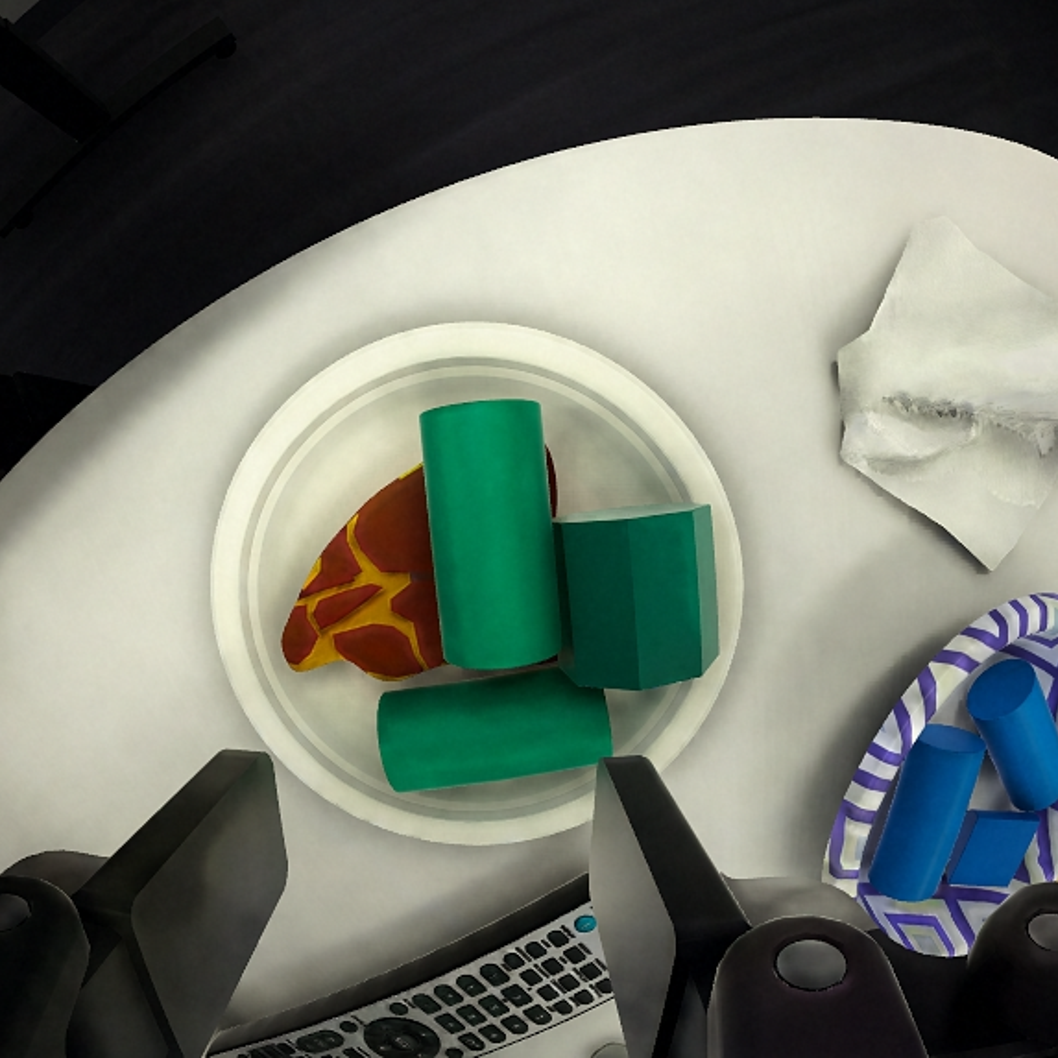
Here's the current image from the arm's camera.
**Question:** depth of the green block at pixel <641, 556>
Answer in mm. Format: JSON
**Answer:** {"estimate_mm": 131}

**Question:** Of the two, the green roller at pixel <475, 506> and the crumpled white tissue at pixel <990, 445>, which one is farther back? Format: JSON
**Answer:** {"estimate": "crumpled white tissue"}

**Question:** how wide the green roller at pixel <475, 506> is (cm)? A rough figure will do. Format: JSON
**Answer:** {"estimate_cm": 3}

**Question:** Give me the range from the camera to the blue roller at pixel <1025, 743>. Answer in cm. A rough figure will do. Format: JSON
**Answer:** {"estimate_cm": 15}

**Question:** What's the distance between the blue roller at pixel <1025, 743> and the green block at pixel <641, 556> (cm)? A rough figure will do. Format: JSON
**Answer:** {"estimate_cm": 17}

